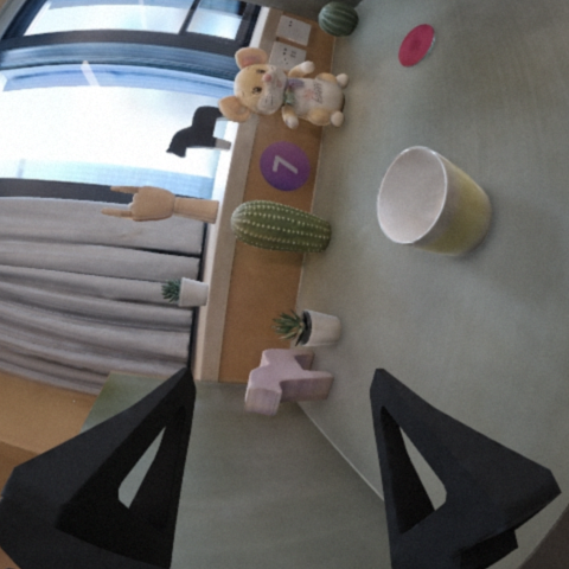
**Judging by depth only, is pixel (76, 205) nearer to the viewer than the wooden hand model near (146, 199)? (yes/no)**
No

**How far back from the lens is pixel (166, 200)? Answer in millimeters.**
613 millimeters

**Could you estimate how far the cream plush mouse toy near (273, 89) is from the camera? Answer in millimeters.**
480 millimeters

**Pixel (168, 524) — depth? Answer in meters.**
0.067 meters

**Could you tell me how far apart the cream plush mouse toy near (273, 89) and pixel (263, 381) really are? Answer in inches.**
21.0 inches

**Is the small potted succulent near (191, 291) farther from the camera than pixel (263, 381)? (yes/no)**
Yes

